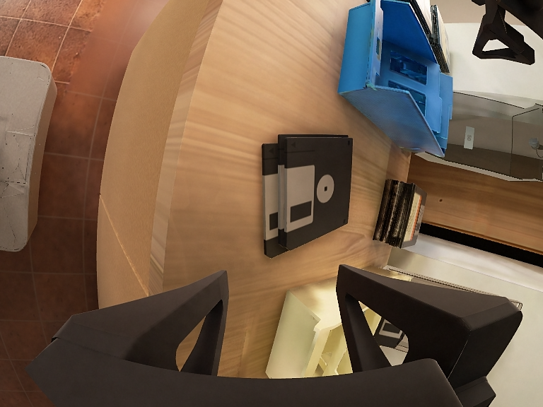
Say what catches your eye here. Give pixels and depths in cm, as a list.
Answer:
- blue plastic crate (404, 109): 21.6 cm
- black floppy disk (329, 186): 22.7 cm

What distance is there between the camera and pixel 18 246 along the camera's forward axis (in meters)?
0.420

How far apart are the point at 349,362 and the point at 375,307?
0.201m

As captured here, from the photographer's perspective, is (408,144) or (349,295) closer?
(349,295)

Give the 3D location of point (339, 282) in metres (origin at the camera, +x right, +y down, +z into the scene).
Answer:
(0.030, 0.035, 0.104)

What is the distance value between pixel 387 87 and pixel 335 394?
22.3 cm

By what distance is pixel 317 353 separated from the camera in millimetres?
174

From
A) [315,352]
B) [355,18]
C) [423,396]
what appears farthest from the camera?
[355,18]

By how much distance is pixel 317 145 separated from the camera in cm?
20.5

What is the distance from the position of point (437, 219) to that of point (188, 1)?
812 mm

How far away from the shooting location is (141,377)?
0.027m

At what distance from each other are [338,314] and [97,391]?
201mm

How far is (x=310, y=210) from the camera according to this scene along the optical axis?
21.5cm

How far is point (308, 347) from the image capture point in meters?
0.191

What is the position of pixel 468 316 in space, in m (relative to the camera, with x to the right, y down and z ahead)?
(0.035, 0.020, 0.032)

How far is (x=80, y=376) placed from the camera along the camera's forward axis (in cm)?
2.5

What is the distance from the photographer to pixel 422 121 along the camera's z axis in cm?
22.9

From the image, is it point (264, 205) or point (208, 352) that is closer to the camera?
point (208, 352)
